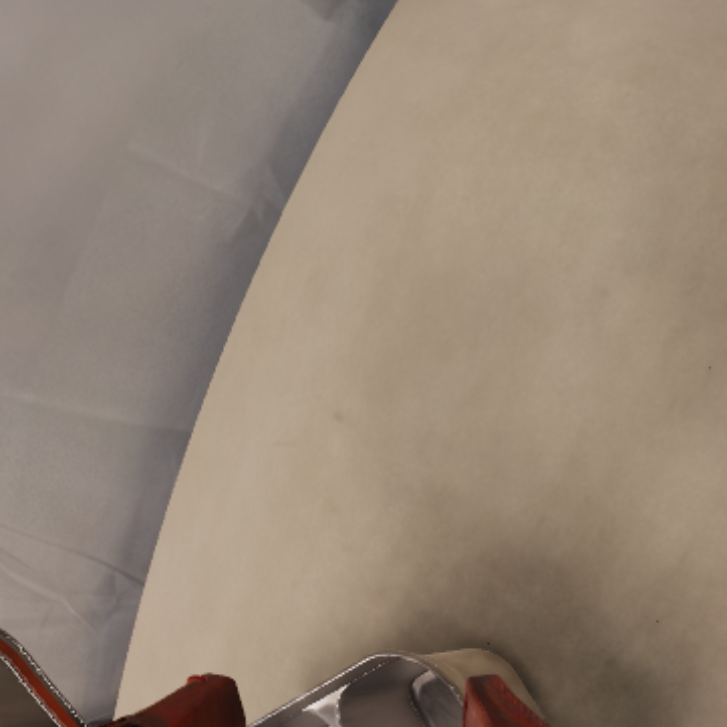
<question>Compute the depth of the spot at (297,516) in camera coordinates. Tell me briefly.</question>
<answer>Roughly 0.34 meters from the viewpoint.</answer>
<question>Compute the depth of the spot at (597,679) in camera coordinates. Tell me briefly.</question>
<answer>Roughly 0.18 meters from the viewpoint.</answer>
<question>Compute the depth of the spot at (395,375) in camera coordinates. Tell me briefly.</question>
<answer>Roughly 0.31 meters from the viewpoint.</answer>
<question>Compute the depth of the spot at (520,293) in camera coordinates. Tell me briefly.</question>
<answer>Roughly 0.26 meters from the viewpoint.</answer>
